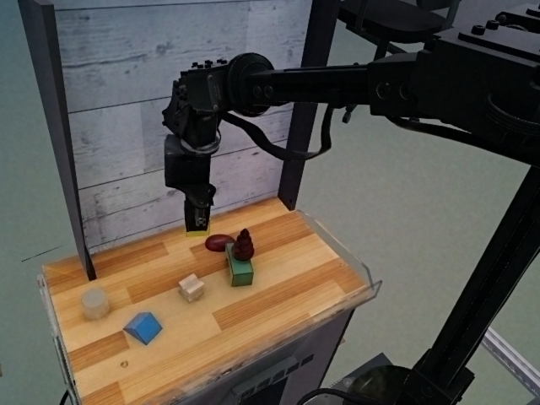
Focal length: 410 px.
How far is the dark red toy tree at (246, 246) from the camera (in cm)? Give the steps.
Physical span ≈ 3.3 cm
Edges: (234, 240), (254, 250)
Span in pixels = sqrt((254 - 234)^2 + (250 - 240)^2) = 22 px
Distance from the camera = focal length * physical span / span in pixels = 410 * 3.3 / 22 = 61.5 cm
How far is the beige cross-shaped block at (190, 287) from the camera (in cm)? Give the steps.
Physical span ≈ 3.4 cm
Edges: (180, 295), (201, 281)
Span in pixels = sqrt((201 - 180)^2 + (295 - 281)^2) = 25 px
Distance from the camera = focal length * physical span / span in pixels = 410 * 3.4 / 25 = 55.8 cm
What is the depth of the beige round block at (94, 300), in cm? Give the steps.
Physical span ≈ 4.0 cm
Edges: (91, 288), (99, 319)
Span in pixels = sqrt((99 - 91)^2 + (319 - 288)^2) = 32 px
Distance from the camera = focal length * physical span / span in pixels = 410 * 4.0 / 32 = 51.2 cm
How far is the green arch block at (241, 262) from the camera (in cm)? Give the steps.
Physical span ≈ 3.0 cm
Edges: (229, 266), (250, 261)
Span in pixels = sqrt((250 - 229)^2 + (266 - 261)^2) = 22 px
Distance from the camera = focal length * physical span / span in pixels = 410 * 3.0 / 22 = 55.9 cm
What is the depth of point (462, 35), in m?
0.148
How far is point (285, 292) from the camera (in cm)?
58.4
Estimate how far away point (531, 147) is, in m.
0.148
